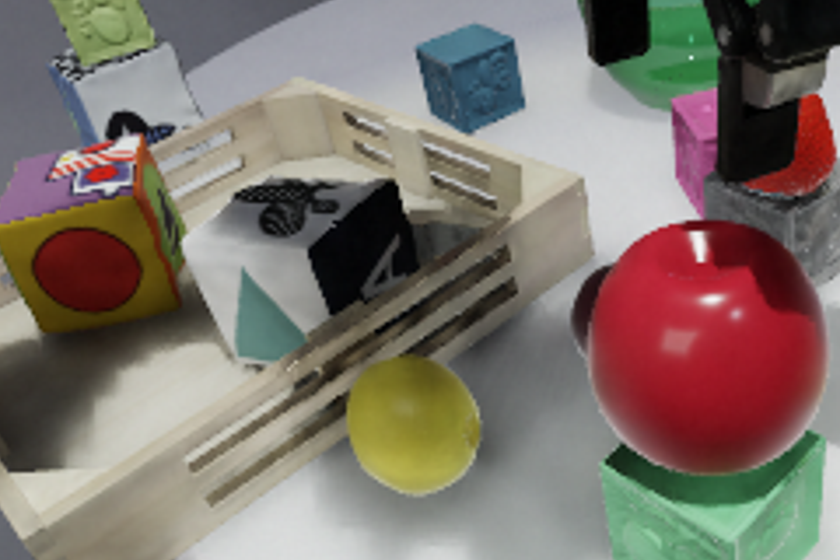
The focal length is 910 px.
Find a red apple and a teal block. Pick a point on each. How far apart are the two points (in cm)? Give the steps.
Red apple: pixel (687, 355), depth ≈ 25.5 cm
Teal block: pixel (463, 64), depth ≈ 62.6 cm
Difference across the image ≈ 19.8 cm
Depth difference = 62.6 - 25.5 = 37.1 cm
Distance = √(difference across the image² + depth difference²) = √(19.8² + 37.1²) = 42.1 cm
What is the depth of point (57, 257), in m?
0.487
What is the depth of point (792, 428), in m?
0.269
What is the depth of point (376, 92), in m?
0.742
